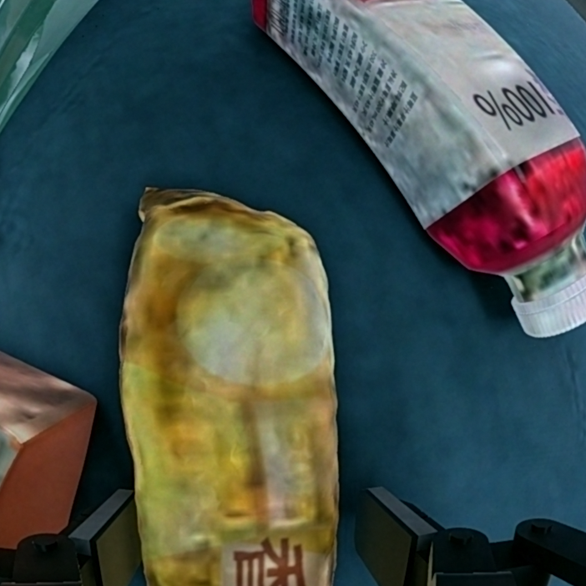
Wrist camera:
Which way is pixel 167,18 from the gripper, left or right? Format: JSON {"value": "left"}
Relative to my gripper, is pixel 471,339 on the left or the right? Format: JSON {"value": "right"}
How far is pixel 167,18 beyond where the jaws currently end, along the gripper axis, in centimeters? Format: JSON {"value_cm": 1.4}
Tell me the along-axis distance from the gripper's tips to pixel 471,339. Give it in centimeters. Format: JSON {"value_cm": 1.4}
